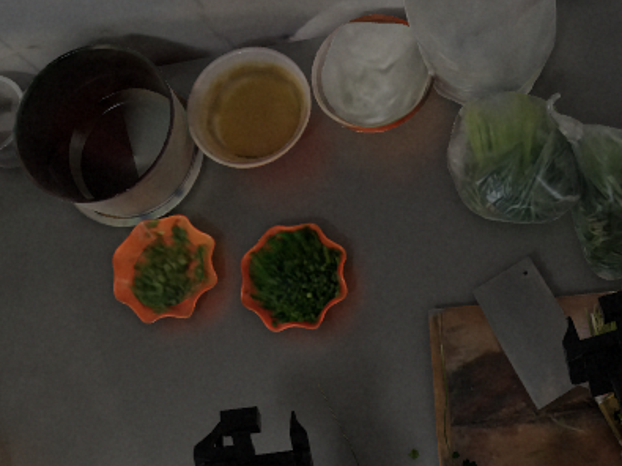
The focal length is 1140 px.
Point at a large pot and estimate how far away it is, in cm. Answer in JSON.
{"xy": [140, 166], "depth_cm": 174.7}
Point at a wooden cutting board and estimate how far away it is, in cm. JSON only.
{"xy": [498, 413], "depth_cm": 155.8}
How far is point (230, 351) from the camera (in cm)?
165.6
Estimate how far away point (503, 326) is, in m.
1.58
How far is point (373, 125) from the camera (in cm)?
163.6
